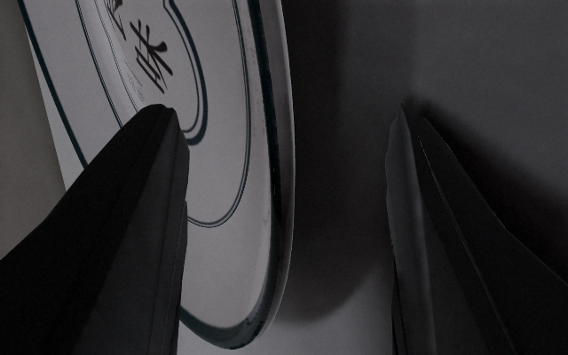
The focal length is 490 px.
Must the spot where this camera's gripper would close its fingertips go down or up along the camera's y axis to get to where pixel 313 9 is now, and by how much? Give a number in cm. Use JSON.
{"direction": "up", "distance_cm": 3.0}

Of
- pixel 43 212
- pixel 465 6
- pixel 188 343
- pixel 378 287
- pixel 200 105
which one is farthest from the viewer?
pixel 43 212

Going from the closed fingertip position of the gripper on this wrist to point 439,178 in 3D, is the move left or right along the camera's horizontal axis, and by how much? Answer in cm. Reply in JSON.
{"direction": "right", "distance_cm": 1.8}

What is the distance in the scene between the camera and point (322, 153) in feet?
0.30

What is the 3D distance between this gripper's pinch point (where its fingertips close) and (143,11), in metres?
0.07

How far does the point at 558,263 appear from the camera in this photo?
0.06 m

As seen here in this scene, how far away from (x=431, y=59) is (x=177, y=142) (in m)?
0.04

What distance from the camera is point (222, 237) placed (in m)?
0.13

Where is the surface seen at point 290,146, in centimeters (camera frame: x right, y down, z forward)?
(0.1, -0.4, 6.0)

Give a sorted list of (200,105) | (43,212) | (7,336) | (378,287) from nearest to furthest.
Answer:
(7,336), (378,287), (200,105), (43,212)

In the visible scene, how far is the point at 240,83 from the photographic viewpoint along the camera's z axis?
0.305 ft

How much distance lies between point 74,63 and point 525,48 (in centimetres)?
17.7

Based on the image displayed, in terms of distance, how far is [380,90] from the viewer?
73mm

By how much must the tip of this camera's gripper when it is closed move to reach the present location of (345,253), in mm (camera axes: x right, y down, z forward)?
(13, 12, 19)

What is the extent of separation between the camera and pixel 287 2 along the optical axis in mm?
84

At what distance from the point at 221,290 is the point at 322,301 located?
0.03m

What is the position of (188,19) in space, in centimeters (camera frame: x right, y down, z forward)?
(-2.0, -3.3, 10.3)

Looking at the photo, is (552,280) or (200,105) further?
(200,105)

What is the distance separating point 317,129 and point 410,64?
1.06 inches

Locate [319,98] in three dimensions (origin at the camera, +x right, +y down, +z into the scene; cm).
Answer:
(0.6, -1.4, 8.6)

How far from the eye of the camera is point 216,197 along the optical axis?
0.12m

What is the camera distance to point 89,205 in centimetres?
4.8

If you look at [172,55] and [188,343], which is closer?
[172,55]

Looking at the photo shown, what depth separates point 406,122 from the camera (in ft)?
0.20

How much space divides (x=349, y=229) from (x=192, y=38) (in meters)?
0.05

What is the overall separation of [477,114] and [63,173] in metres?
0.48

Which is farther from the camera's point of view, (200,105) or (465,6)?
(200,105)
